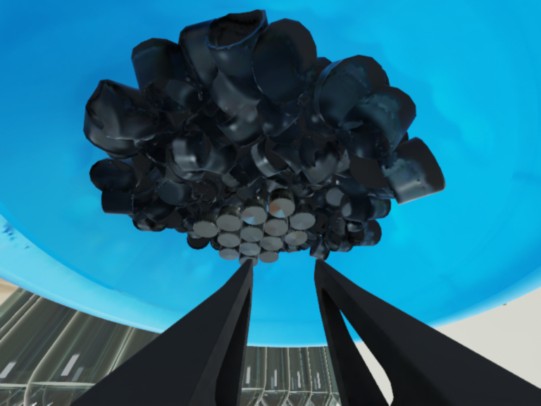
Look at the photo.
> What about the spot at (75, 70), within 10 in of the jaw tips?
Yep.
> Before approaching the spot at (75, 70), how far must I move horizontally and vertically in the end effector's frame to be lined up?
Left by 4.2 in; up by 4.0 in.
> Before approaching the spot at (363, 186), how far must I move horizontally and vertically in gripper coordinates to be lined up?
Right by 2.8 in; up by 1.2 in.
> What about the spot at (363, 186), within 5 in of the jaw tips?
Yep.
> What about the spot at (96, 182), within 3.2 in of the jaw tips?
Nope.
